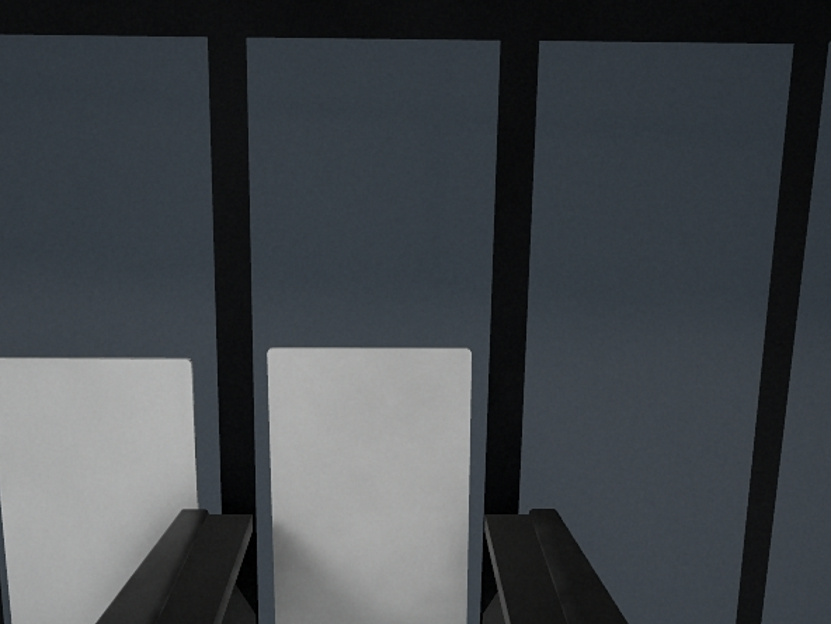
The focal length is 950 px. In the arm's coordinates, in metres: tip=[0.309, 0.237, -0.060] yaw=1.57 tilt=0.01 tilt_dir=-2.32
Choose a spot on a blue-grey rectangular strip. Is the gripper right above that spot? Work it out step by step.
Blue-grey rectangular strip: pixel (642, 467)
Going straight down, the gripper lands at: (369, 562)
Gap right in the image ≈ 0.047 m
Gap up in the image ≈ 0.017 m
Image right, in the arm's axes = (cos(yaw), sin(yaw)) = (cos(1.57), sin(1.57)) = (0.001, 1.000)
Image up, in the arm's axes = (-sin(yaw), cos(yaw)) = (-1.000, 0.001)
Move = gap right * image right + gap up * image up = 0.047 * (0.001, 1.000) + 0.017 * (-1.000, 0.001) = (-0.017, 0.047) m
New position = tip + move = (0.309, 0.237) + (-0.017, 0.047) = (0.292, 0.284) m
Distance to move = sqrt((-0.017)^2 + 0.047^2) = 0.050 m
Lined up (within 0.02 m)? 0.050 >= 0.02, so no
